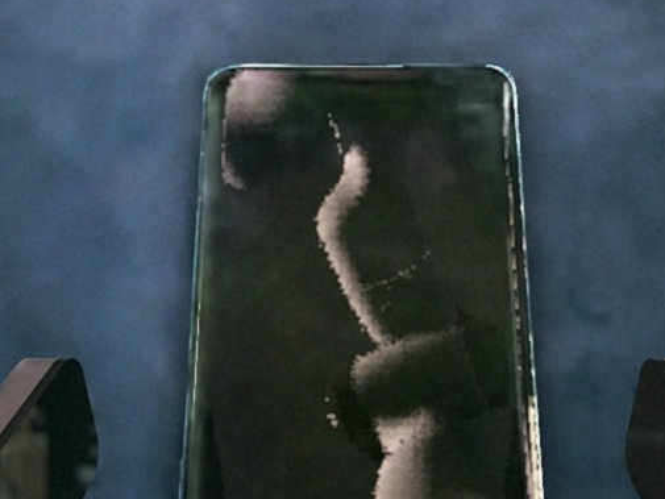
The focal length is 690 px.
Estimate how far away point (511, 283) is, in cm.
15.1
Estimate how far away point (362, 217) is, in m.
0.155
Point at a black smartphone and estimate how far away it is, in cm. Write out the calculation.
Pixel: (358, 449)
Edges: (189, 333), (531, 333)
Apparent span = 531 − 189 = 342 px
True span ≈ 7.4 cm
Depth = focal length × true span / apparent span = 690 × 7.4 / 342 = 14.9 cm
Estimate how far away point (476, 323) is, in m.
0.149
